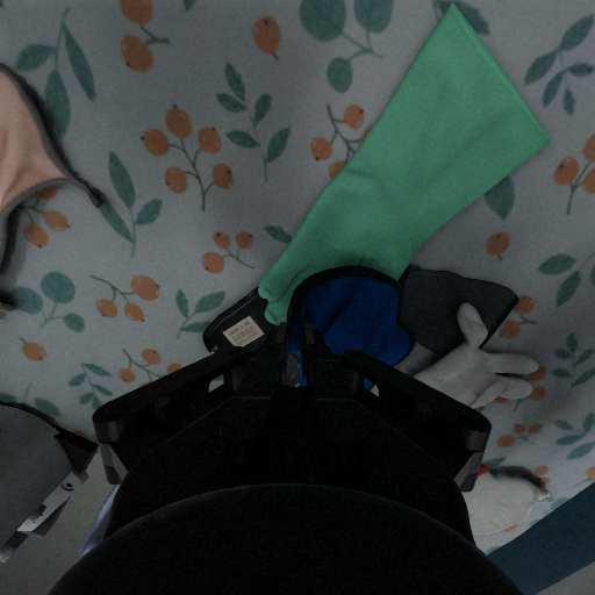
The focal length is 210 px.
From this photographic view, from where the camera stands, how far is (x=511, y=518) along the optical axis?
0.968ft

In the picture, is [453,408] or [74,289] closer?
[453,408]

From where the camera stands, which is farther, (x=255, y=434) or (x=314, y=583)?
(x=255, y=434)

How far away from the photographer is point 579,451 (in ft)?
0.936

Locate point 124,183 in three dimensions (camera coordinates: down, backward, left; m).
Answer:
(-0.102, -0.191, 0.154)

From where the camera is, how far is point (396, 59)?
0.545ft

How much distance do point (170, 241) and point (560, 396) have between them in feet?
1.575

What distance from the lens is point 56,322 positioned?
0.752 ft

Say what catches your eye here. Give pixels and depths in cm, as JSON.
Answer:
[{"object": "white glove", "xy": [465, 373], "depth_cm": 24.1}, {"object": "gray cloth", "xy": [424, 293], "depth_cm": 21.8}, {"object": "green rubber glove", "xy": [459, 145], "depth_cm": 17.9}]

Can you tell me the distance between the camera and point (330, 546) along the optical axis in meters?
0.020

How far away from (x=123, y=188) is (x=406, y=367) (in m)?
0.339

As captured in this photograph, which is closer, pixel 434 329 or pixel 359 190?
pixel 359 190

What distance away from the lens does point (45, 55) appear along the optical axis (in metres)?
0.165

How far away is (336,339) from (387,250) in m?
0.098

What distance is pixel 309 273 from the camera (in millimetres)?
210

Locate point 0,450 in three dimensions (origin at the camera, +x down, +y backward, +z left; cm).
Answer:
(16.4, -22.8, 31.8)

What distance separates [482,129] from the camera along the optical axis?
176 mm

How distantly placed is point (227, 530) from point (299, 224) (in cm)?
20.2
